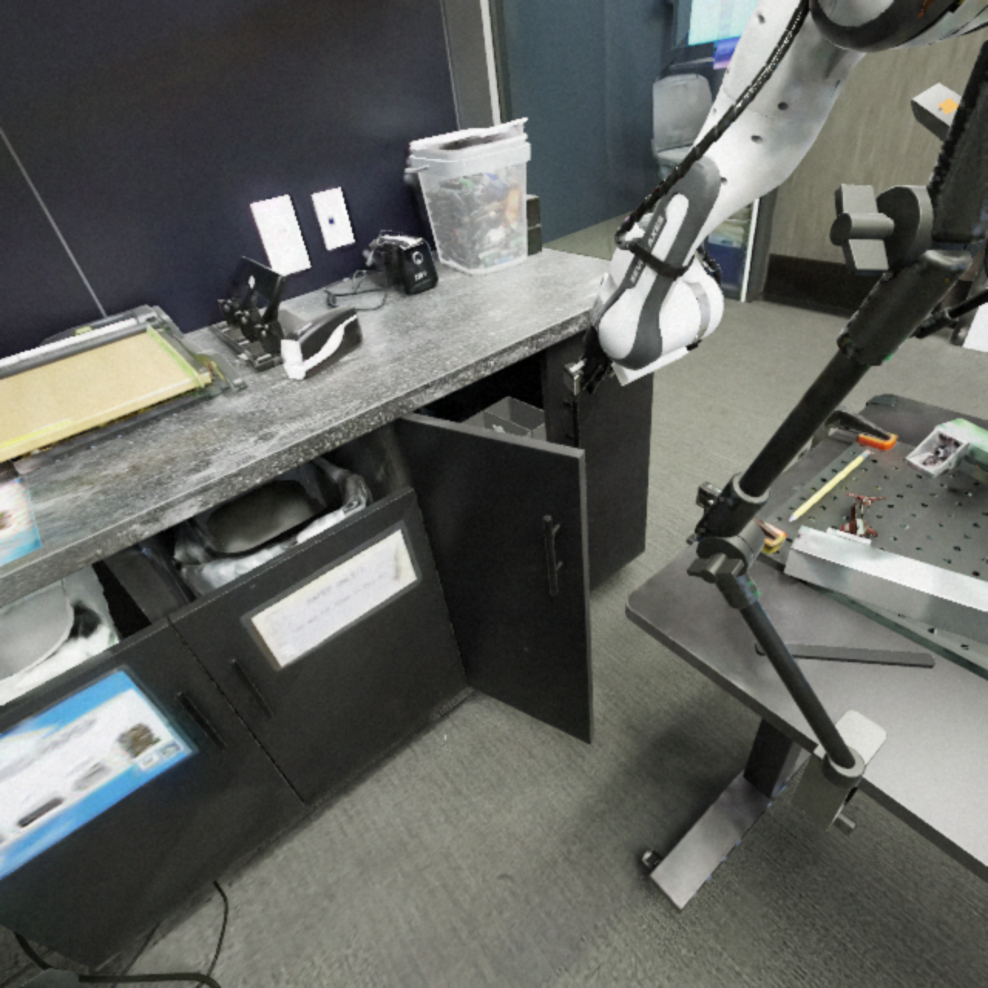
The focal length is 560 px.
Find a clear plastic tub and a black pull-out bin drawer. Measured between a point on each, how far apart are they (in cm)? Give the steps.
Clear plastic tub: at (485, 212), depth ≈ 116.5 cm
Black pull-out bin drawer: at (328, 641), depth ≈ 97.9 cm
Offset across the image ≈ 88.1 cm
Depth offset = 116.5 - 97.9 = 18.6 cm
Total distance = √(offset across the image² + depth offset²) = √(88.1² + 18.6²) = 90.0 cm
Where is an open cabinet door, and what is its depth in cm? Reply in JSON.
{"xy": [533, 568], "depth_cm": 91.3}
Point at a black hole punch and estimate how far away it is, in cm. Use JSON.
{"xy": [255, 348], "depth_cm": 103.0}
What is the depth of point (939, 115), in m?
0.672
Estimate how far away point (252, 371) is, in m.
0.982
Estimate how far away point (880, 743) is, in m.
0.460
